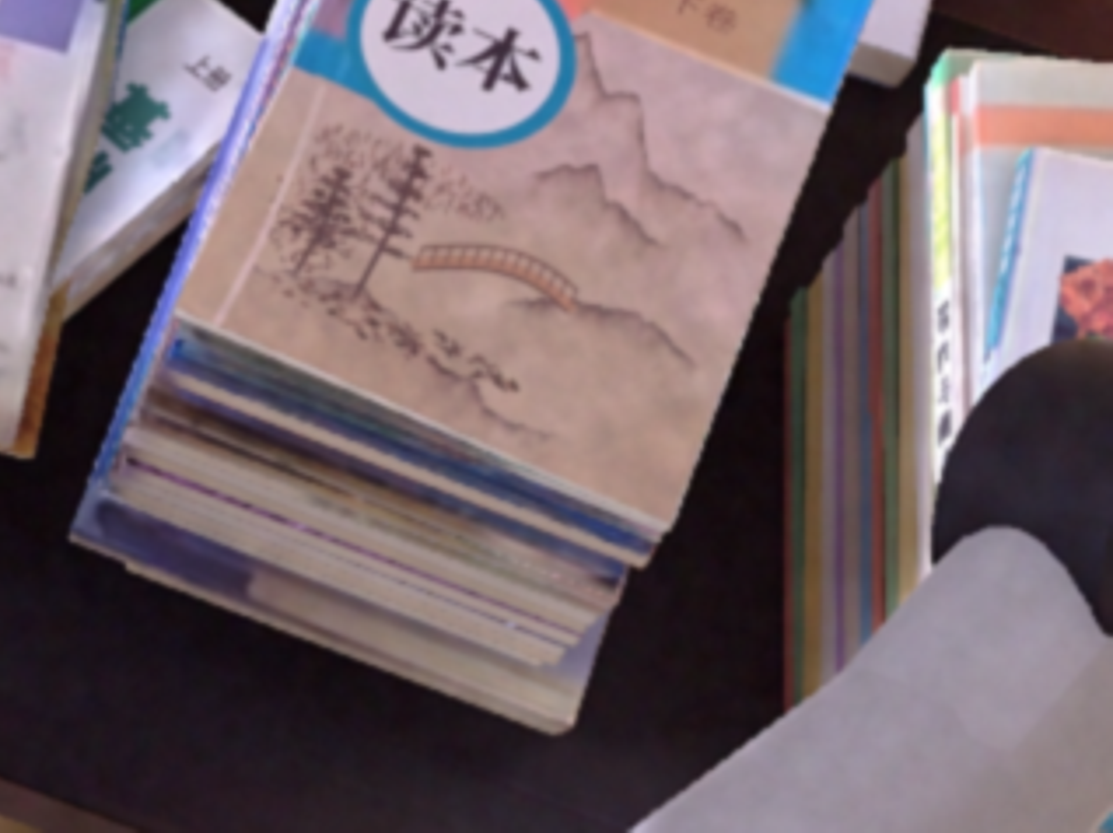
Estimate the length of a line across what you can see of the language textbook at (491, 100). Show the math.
Physical size ~ 18.2 cm
Endpoints: (311, 22), (783, 227)
Size in the image = sqrt((783 - 311)**2 + (227 - 22)**2) = 515 px
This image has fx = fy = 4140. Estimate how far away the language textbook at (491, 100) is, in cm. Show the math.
Depth = focal length * physical size / size in the image = 4140 * 18.2 / 515 = 146.3 cm
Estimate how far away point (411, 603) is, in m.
1.562
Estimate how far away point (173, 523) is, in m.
1.586
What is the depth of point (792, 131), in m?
1.483
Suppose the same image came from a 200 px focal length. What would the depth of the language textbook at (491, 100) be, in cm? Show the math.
Depth = focal length * physical size / size in the image = 200 * 18.2 / 515 = 7.1 cm
